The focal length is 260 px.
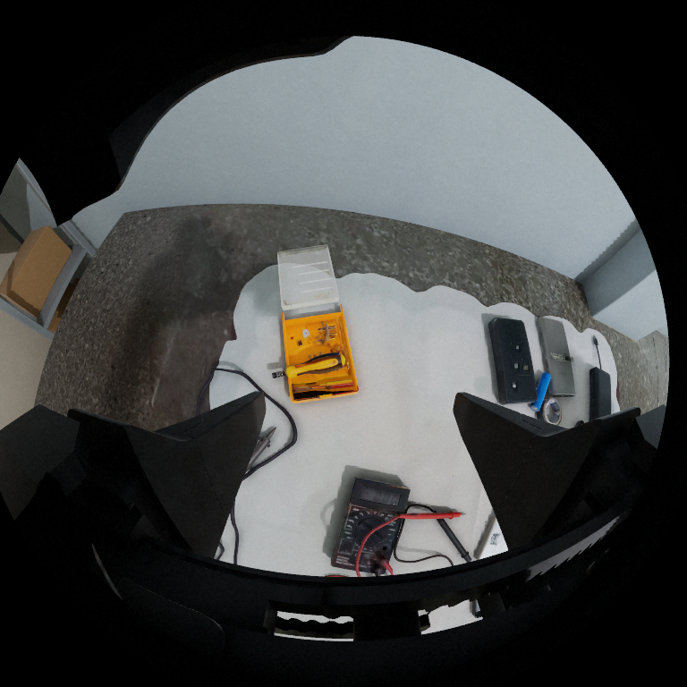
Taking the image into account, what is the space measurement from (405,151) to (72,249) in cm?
122.0

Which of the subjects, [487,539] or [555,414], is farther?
[555,414]

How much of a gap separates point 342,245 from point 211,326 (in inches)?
10.14

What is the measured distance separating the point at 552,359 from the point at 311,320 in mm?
417

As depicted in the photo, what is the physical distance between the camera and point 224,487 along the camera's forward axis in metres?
0.070

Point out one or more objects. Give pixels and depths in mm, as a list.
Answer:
- black power cord (199,404): 315 mm
- plastic container (308,346): 354 mm
- black power bank (520,363): 334 mm
- grey metal power bank (558,339): 364 mm
- yellow black screwdriver (326,362): 313 mm

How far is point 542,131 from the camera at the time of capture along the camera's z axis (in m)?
0.203

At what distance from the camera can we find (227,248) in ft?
1.387

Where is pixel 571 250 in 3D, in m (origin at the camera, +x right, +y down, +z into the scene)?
(0.491, -0.202, 0.376)

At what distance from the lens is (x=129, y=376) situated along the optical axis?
0.325 metres

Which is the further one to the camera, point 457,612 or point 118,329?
point 118,329

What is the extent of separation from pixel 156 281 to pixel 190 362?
202mm

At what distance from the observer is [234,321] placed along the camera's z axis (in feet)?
1.204

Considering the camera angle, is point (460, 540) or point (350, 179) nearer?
point (460, 540)

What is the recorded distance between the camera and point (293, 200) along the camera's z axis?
457 mm

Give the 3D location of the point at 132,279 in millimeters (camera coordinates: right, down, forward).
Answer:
(-436, -132, 397)

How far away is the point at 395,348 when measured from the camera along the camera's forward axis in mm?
360

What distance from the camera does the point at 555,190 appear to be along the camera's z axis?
281mm
